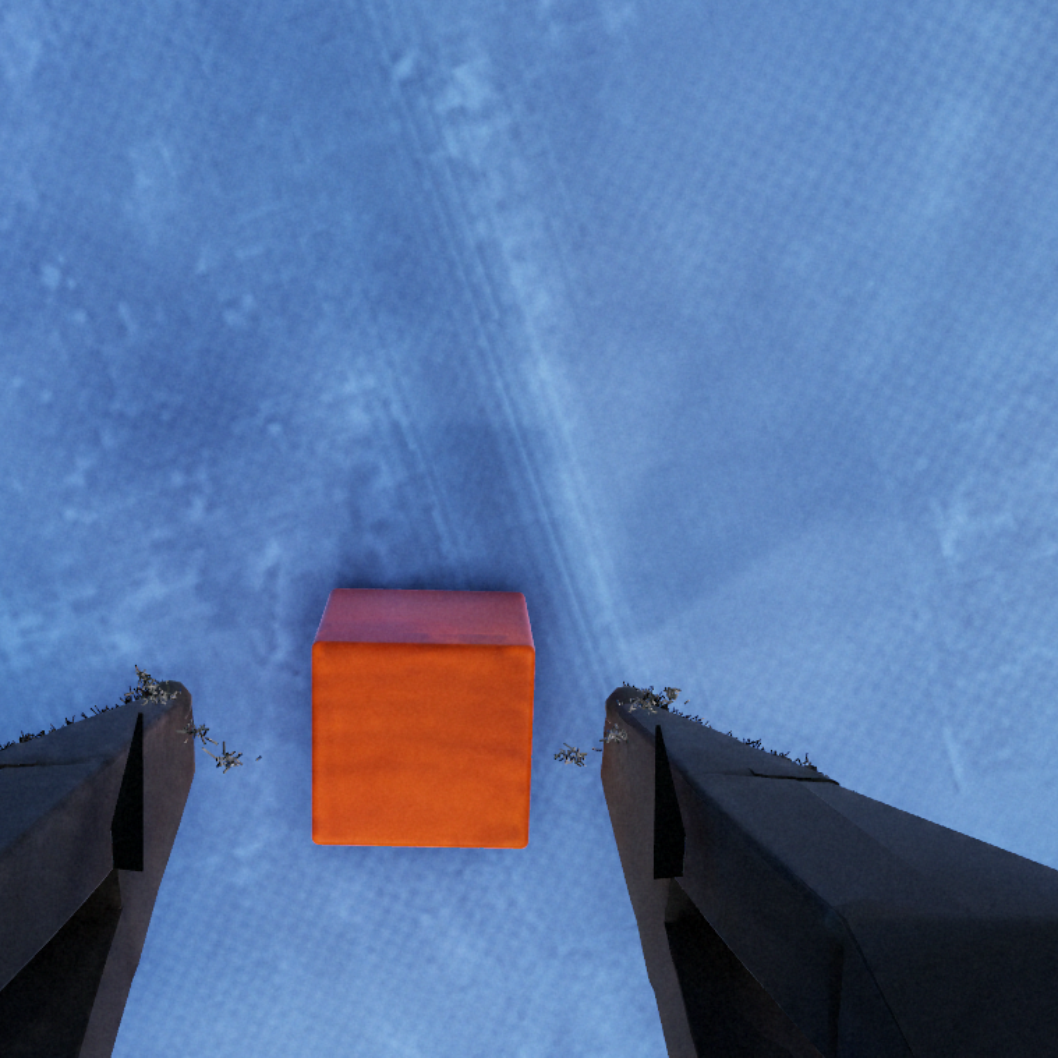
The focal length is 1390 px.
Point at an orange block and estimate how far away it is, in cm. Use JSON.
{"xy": [406, 671], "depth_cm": 15.6}
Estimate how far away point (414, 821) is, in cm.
16.0
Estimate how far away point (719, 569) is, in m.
0.180
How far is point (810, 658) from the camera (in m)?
0.182
